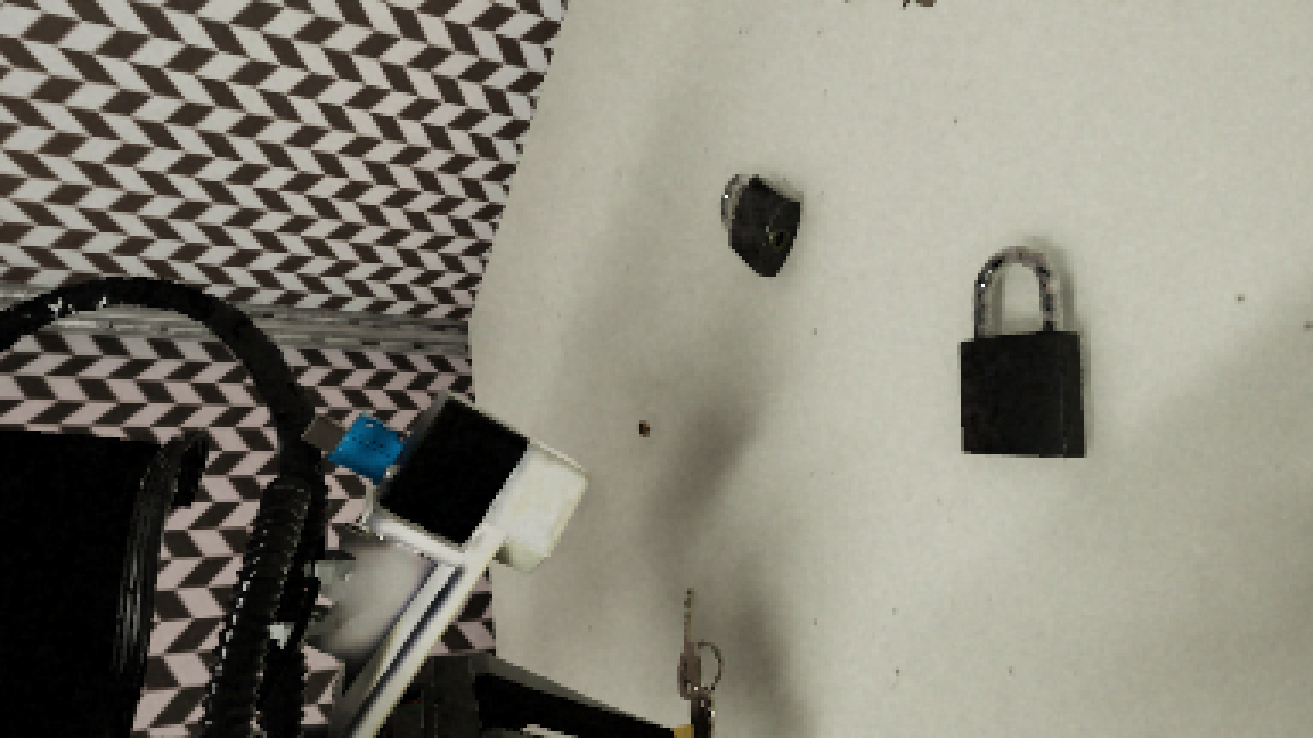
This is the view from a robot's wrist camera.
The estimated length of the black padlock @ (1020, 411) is 0.051 meters.
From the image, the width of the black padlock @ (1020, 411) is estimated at 0.031 meters.
